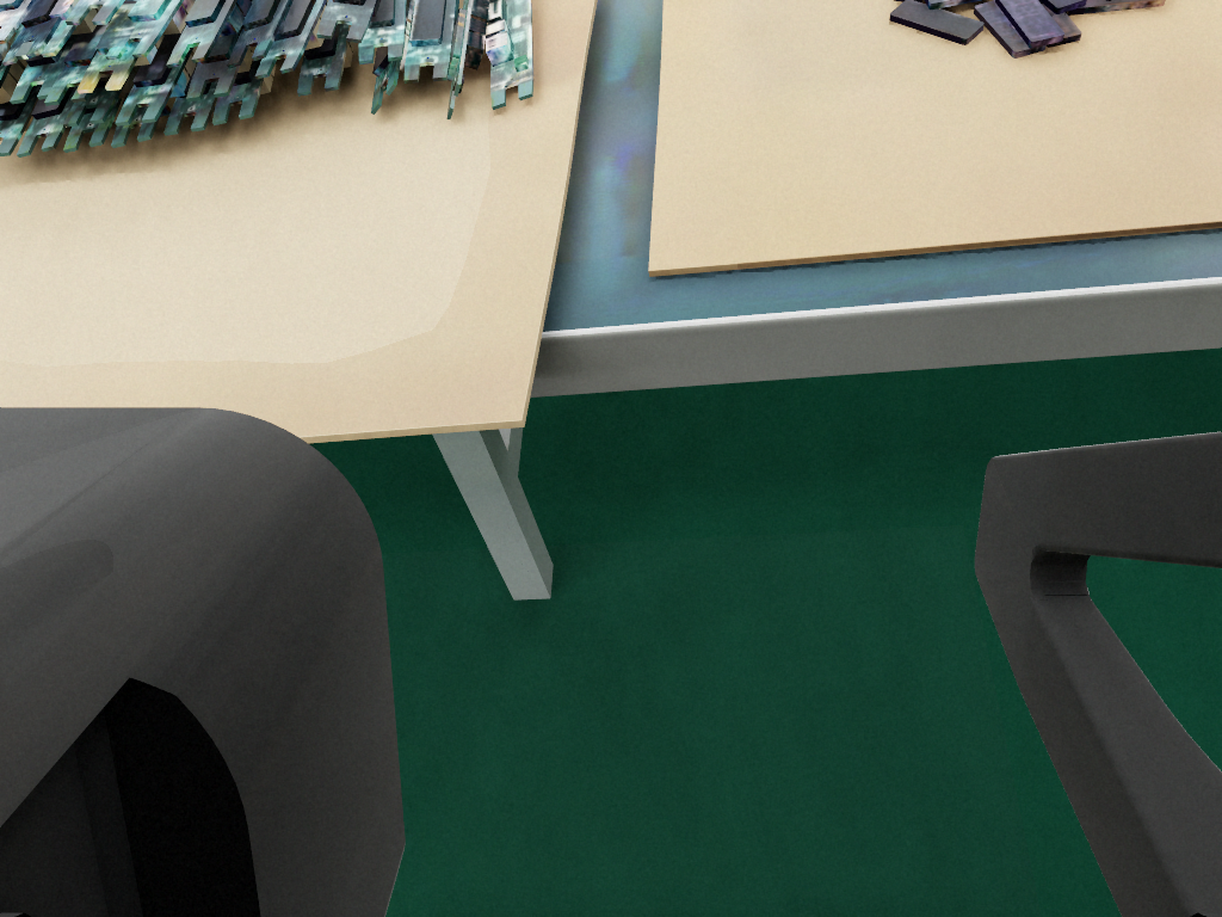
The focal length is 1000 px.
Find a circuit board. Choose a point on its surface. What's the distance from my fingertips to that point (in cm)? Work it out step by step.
Where the fingertips would meet: pixel (551, 514), depth ≈ 11.5 cm
Circuit board: pixel (505, 71), depth ≈ 32.5 cm
Ahead = object depth - fingertip depth = 32.5 - 11.5 = 21.0 cm
Right of the fingertips ≈ -2.8 cm
Down from the fingertips ≈ -13.3 cm
Straight-line distance = √(ahead² + right² + down²) = √(21.0² + (-2.8)² + (-13.3)²) = 25.0 cm
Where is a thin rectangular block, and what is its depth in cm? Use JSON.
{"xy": [1018, 11], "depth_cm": 30.3}
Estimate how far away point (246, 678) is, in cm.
2.4
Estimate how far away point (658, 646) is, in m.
1.002
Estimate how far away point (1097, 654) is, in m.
0.096
